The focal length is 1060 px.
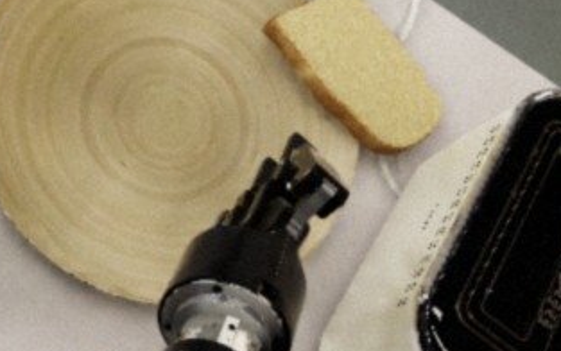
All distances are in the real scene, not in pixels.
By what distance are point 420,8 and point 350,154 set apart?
0.176m

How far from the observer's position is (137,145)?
791 mm

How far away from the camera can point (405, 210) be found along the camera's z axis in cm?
80.8

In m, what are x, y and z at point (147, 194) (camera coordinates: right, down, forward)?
(-0.098, 0.014, 0.782)

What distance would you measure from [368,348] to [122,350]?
175 mm

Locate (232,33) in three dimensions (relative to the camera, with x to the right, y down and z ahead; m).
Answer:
(-0.039, -0.114, 0.841)

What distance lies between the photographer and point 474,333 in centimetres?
65.5

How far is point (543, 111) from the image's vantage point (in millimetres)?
723

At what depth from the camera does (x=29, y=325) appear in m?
0.734

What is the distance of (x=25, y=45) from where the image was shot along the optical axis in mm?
769

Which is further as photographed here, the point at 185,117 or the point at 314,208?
the point at 185,117

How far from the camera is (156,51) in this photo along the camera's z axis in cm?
81.9

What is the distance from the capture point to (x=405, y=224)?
2.567 ft

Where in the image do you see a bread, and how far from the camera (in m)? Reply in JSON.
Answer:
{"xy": [323, 33], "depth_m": 0.826}

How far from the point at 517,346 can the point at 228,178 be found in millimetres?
257

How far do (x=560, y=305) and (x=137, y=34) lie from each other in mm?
370
